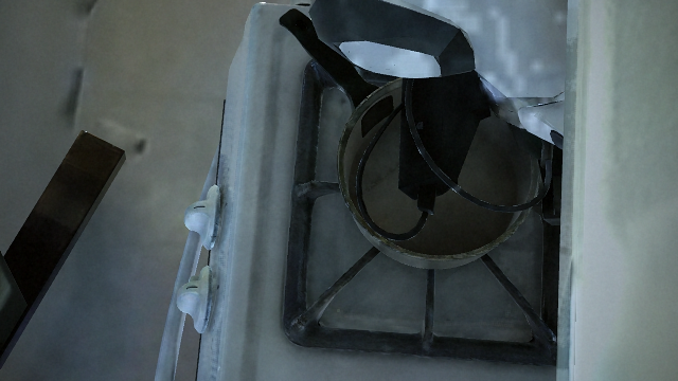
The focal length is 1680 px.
Out of point (481, 35) and the burner grate at (430, 347), which is closer in?
Answer: Point (481, 35).
Compute the depth of the stove knob at (199, 309) in camera coordinates.
Answer: Roughly 1.44 meters.
Which is the more faraway one, point (132, 38) or point (572, 183)?
Answer: Point (132, 38).
What's the range from the camera to point (343, 183)?
Answer: Roughly 1.34 meters.
